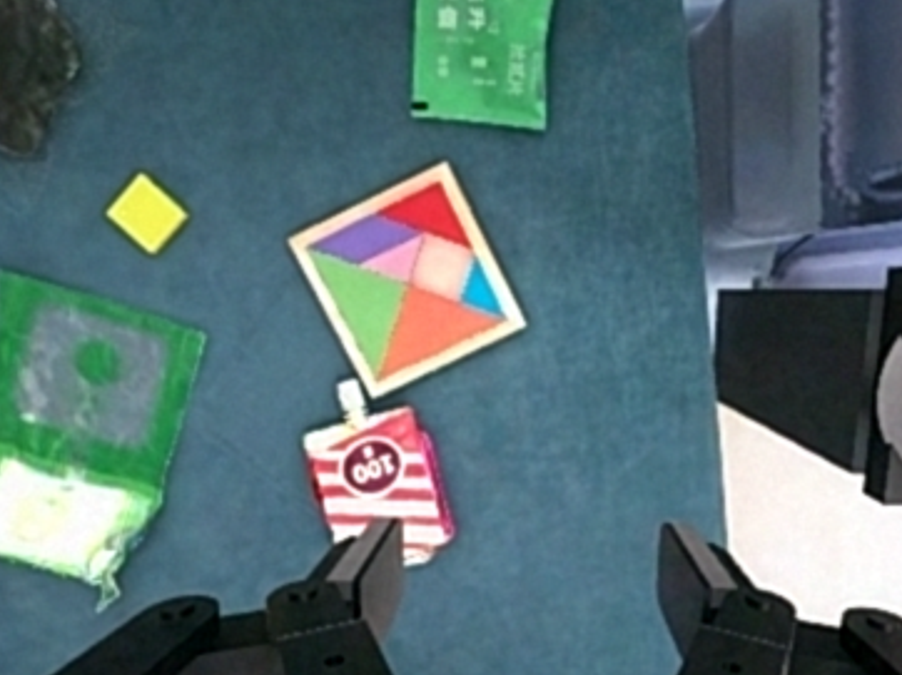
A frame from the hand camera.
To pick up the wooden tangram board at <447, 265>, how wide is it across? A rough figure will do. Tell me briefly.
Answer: Best guess: 0.12 m.
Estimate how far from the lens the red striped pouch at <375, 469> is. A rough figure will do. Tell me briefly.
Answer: Depth: 0.41 m.
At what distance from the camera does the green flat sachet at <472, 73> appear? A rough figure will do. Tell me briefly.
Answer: Estimated at 0.38 m.
